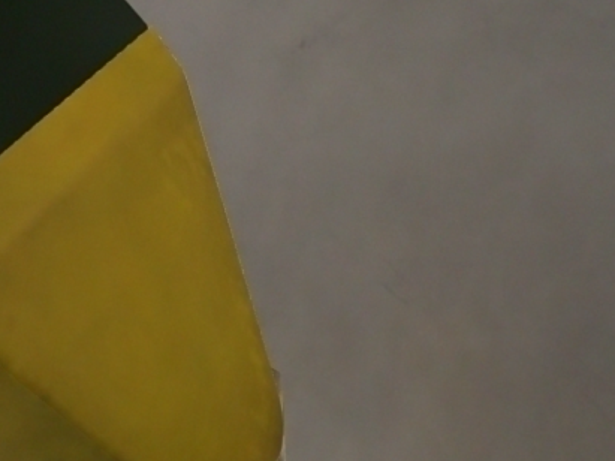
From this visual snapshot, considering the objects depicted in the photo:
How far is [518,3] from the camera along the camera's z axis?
26.4 centimetres

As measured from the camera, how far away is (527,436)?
24.6cm

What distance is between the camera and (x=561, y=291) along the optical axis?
0.250 meters

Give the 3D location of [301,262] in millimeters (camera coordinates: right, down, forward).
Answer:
(-2, 8, 266)

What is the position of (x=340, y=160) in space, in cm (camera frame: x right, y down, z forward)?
(0.8, -1.8, 26.8)

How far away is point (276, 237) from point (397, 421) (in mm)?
56

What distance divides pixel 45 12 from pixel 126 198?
1.8 cm

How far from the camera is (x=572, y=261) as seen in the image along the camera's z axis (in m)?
0.251

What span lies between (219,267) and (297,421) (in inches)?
6.98

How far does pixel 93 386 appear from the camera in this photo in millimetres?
76

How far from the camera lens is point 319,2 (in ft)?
0.908

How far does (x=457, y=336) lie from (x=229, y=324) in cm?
17.1

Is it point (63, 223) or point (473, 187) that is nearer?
point (63, 223)

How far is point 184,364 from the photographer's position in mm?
84

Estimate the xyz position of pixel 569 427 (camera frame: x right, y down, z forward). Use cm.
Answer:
(6.1, 4.6, 24.4)

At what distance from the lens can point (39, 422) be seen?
0.074 metres

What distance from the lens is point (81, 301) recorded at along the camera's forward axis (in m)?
0.075

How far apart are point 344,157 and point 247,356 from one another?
18.0cm

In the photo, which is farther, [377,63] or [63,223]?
[377,63]
